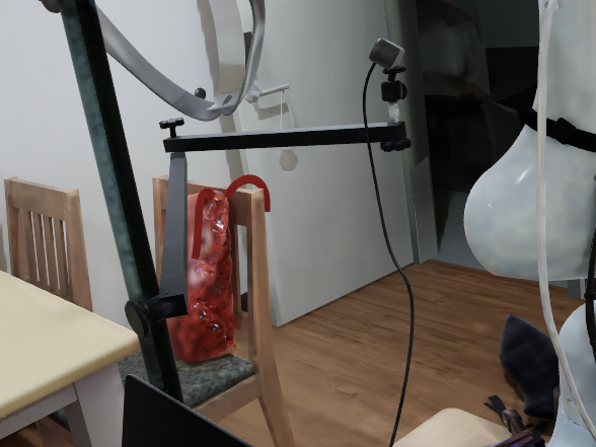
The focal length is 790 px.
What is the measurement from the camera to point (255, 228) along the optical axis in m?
1.873

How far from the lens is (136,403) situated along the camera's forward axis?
608 mm

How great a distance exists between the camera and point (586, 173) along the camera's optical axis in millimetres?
644

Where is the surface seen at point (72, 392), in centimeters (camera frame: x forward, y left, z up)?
(149.7, 43.2, -32.4)

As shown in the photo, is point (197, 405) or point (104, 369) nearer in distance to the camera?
point (104, 369)

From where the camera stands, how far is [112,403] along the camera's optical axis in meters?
1.551

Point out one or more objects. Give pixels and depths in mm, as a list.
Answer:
- dining chair [36, 204]: 2317 mm

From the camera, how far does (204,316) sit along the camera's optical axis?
74.26 inches

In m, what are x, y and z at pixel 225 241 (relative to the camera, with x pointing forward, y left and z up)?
(1.899, 0.175, -0.044)

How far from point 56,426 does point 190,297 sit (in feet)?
1.497

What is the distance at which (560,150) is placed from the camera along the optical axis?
647 millimetres

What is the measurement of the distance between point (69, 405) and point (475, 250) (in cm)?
109.8

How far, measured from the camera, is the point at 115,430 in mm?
1564

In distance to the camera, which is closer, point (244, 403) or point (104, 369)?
point (104, 369)

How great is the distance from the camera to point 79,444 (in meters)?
1.585

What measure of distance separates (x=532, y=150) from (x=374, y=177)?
1.396 ft

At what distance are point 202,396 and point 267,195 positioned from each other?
1.646 ft

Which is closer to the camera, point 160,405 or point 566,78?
point 160,405
